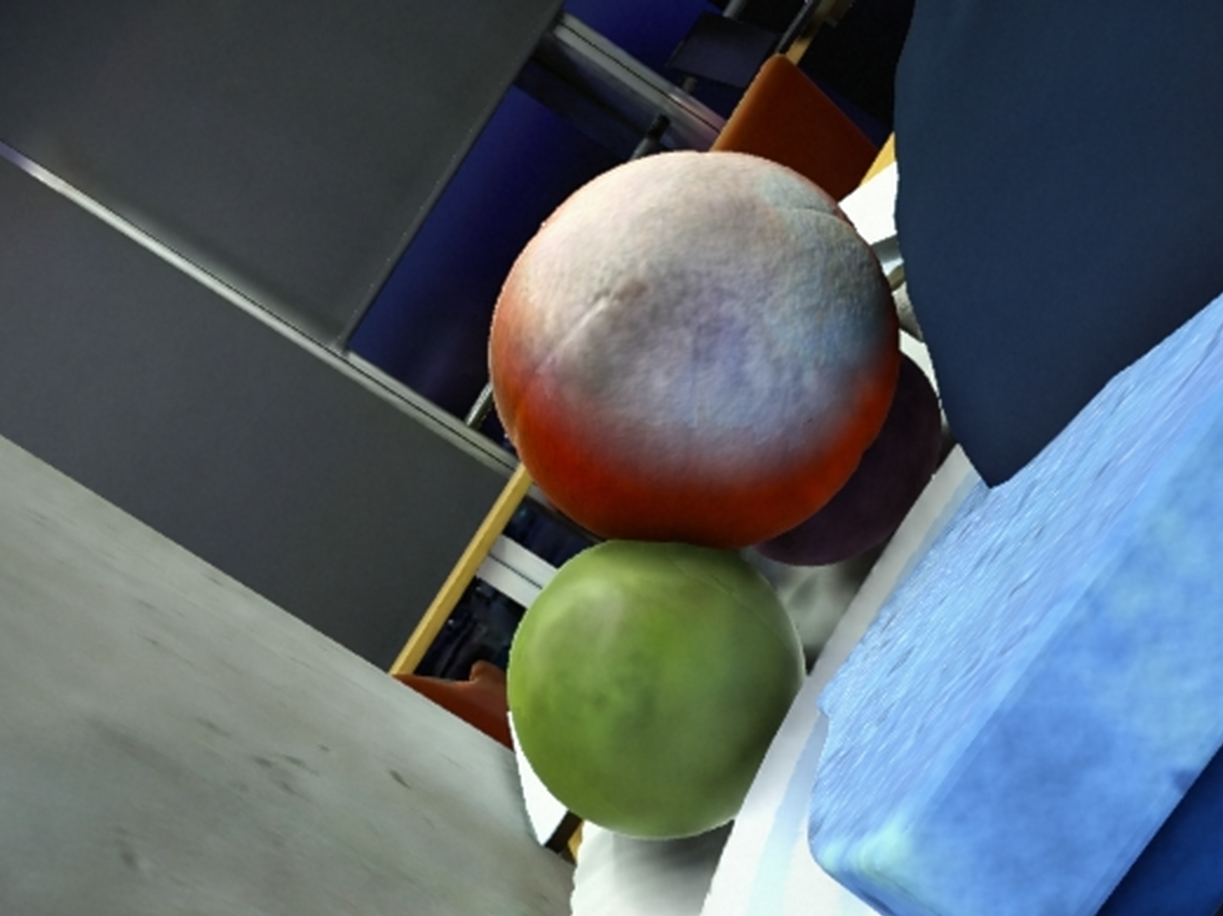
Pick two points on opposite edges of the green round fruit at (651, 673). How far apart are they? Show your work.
Actual span ≈ 6.0 cm
Opposite edges: (580, 816), (713, 550)
Apparent span = √((713 - 580)² + (816 - 550)²) = 297 px
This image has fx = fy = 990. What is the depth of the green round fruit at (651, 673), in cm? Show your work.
Distance from the camera = focal length × actual span / apparent span = 990 × 6.0 / 297 = 20.0 cm
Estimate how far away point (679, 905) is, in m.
0.195
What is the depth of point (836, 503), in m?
0.205
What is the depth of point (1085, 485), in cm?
9.1
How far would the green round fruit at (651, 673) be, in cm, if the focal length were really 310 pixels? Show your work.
Distance from the camera = focal length × actual span / apparent span = 310 × 6.0 / 297 = 6.3 cm
